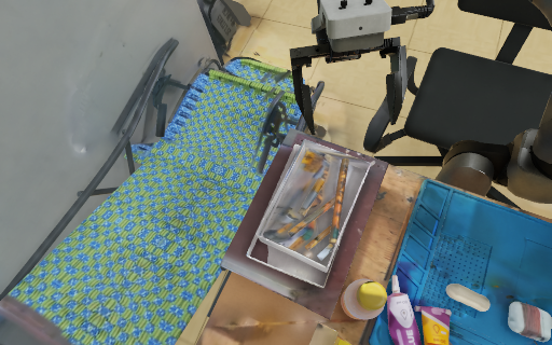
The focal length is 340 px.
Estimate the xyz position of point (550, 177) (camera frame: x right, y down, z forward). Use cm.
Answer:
(48.1, 0.9, 59.0)

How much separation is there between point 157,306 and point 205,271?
0.476 ft

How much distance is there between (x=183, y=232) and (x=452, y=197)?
2.392 ft

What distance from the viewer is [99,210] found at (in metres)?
1.04

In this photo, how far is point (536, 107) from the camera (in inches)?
39.44

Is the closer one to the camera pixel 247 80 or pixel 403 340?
pixel 403 340

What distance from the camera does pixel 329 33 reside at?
26.5 cm

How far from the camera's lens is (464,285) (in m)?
0.53

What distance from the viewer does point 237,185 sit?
1.13 m

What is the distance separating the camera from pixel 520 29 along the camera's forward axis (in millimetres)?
1024

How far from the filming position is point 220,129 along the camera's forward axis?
1.25 meters

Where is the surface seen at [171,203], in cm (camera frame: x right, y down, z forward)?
(-33.1, 9.8, 107.1)

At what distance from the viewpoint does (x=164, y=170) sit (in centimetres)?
115.8

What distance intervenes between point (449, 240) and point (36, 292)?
97.9cm

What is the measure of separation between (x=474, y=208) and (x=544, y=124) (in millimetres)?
166

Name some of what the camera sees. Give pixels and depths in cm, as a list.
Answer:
- purple glue tube (396, 305): 50.5 cm
- long thin cylinder (344, 167): 49.2 cm
- earbud charging case (521, 319): 48.2 cm
- tray (303, 268): 48.1 cm
- white case shell (478, 300): 49.5 cm

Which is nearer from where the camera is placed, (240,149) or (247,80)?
(240,149)

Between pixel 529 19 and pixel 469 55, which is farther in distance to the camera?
pixel 469 55
